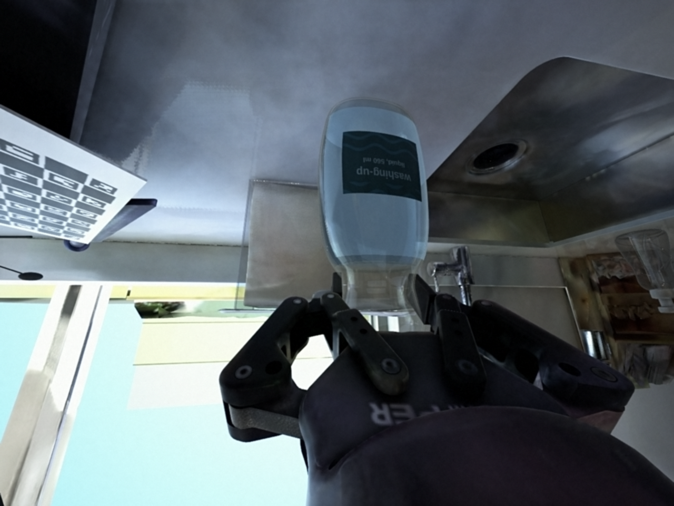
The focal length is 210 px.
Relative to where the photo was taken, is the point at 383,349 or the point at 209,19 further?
the point at 209,19

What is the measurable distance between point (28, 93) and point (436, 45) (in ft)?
0.800

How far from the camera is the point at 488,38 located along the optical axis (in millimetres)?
144

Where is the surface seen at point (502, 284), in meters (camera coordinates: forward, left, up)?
(0.689, -0.542, -0.103)

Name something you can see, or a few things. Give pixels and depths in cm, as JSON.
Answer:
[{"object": "checkerboard board", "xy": [87, 181], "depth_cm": 15.9}, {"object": "faucet", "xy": [462, 259], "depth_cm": 59.2}, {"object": "dish soap bottle", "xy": [359, 235], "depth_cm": 13.8}, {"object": "clear soap pump bottle", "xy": [657, 272], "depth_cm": 46.8}]

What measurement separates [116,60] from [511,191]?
2.713ft

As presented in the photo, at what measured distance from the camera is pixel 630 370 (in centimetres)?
65.7

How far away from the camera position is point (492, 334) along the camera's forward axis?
0.119 m

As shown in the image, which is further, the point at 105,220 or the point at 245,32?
the point at 105,220

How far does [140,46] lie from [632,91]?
66.8 centimetres

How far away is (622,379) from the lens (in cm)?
7.0

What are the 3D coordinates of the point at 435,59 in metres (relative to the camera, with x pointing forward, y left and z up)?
(0.155, -0.073, 0.143)

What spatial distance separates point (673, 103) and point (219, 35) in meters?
0.713

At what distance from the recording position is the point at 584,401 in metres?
0.070

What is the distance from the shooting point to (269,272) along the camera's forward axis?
26.7 centimetres

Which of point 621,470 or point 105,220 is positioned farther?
point 105,220

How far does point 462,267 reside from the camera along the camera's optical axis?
0.587 m

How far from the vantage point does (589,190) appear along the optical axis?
54.7 centimetres
